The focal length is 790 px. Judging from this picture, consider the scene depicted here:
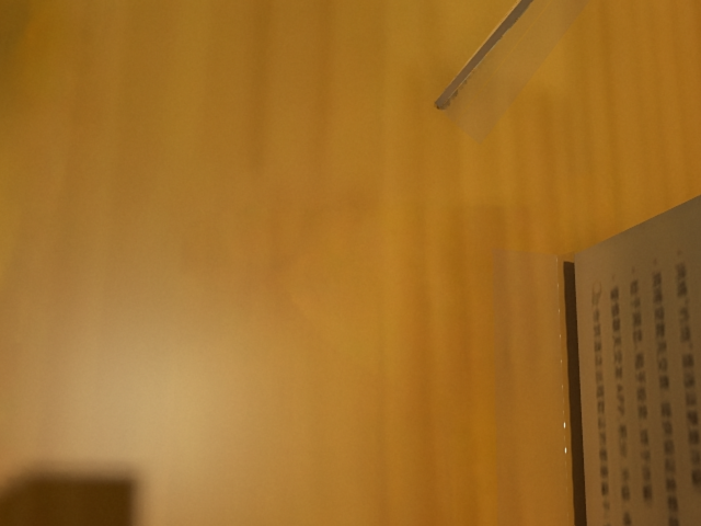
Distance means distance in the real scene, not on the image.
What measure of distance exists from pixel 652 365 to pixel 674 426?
1.6 cm

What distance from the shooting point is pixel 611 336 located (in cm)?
20.9

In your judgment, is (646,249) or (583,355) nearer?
(646,249)

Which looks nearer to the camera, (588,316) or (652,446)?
(652,446)

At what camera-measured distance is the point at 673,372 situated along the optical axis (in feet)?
0.60

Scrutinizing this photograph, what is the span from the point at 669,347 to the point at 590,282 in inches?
1.55

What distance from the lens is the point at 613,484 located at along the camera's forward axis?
0.663 feet

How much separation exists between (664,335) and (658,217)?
29 millimetres

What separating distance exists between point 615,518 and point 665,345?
48 millimetres

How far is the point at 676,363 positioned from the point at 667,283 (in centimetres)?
1.9

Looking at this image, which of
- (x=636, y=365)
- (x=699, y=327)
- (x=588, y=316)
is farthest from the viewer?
(x=588, y=316)

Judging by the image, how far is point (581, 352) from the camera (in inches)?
8.78

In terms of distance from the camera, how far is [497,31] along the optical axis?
198 mm

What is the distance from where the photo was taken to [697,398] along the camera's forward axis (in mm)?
175

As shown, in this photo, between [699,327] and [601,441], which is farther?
[601,441]

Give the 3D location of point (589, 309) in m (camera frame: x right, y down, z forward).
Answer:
(0.067, 0.013, 0.221)

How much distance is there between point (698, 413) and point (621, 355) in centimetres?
3.2

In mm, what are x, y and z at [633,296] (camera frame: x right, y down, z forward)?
(73, 9, 201)

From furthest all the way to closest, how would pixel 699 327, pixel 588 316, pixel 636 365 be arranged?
pixel 588 316
pixel 636 365
pixel 699 327

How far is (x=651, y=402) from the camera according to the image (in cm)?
19.1

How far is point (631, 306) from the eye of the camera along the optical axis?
0.20 m

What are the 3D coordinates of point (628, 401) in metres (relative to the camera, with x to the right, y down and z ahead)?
(0.070, 0.035, 0.200)

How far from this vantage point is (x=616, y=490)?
201 mm
